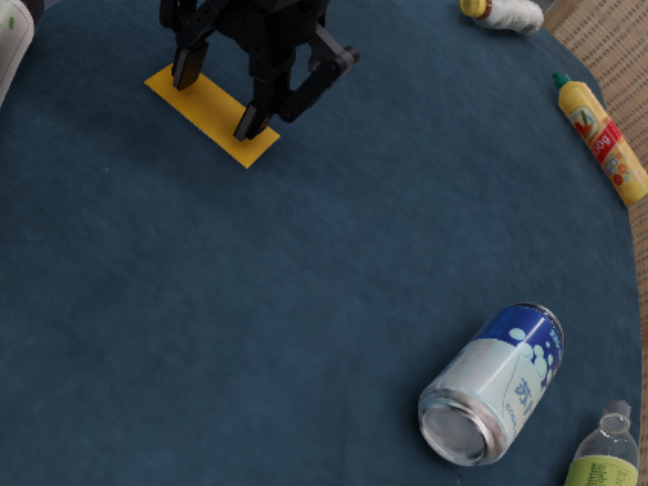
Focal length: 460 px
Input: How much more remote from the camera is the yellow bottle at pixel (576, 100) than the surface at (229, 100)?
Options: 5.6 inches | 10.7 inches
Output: 10.7 inches
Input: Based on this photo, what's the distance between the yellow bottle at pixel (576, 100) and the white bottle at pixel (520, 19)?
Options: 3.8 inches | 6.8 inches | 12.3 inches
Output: 6.8 inches
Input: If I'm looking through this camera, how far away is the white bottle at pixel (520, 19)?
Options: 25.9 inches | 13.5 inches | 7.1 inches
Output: 25.9 inches
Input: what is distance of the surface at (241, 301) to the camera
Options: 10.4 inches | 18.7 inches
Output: 10.4 inches
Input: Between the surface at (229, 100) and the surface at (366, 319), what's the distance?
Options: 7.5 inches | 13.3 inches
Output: 7.5 inches
